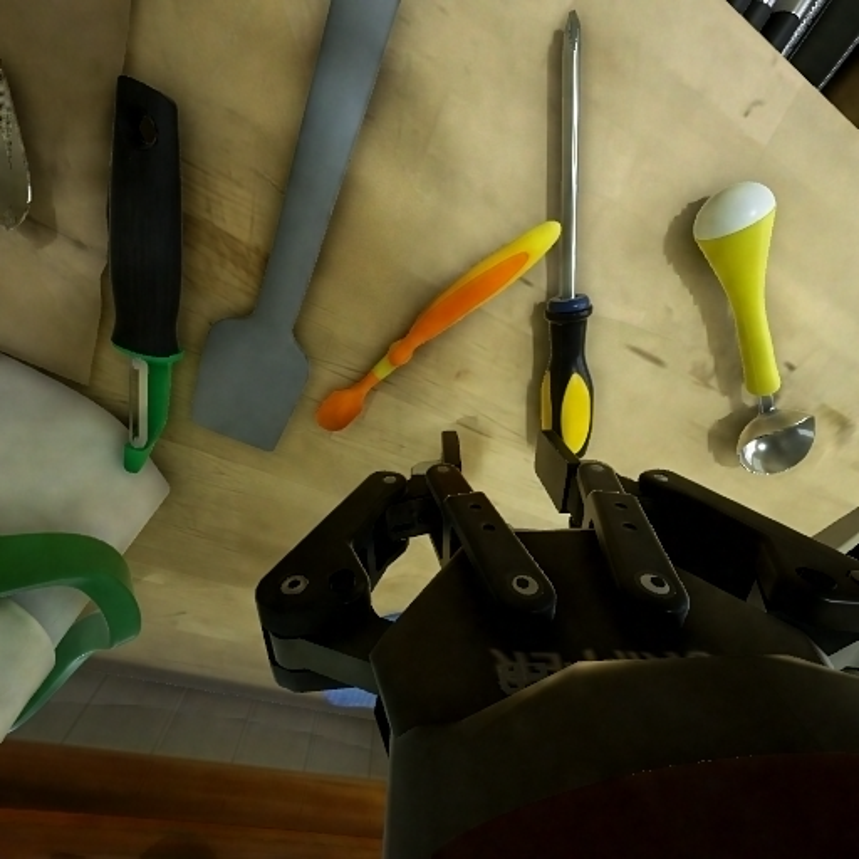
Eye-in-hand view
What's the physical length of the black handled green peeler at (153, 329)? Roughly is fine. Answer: 18 centimetres
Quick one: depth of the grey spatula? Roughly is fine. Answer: 20 centimetres
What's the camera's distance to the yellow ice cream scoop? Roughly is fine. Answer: 15 centimetres
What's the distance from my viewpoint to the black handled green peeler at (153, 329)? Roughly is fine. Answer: 17 centimetres
